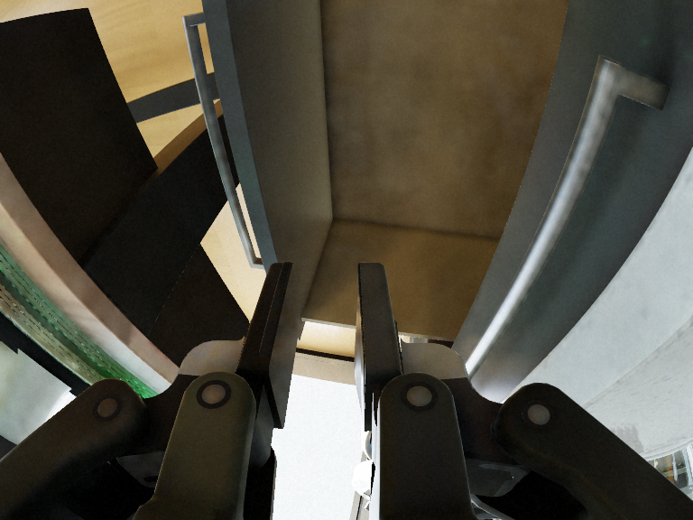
required lateral move for the spot at (299, 98) ... left
in-plane offset from the gripper's centerline to the spot at (567, 108) ... 14.6cm right and 4.9cm up
fingertip move to the spot at (618, 67) (L/R, U/D, F/B) ... 10.1cm right, 7.3cm up and 2.9cm forward
the spot at (567, 108) approach depth from the gripper tips ... 12.2cm
fingertips to the spot at (299, 98) along approach axis ... 37.6cm
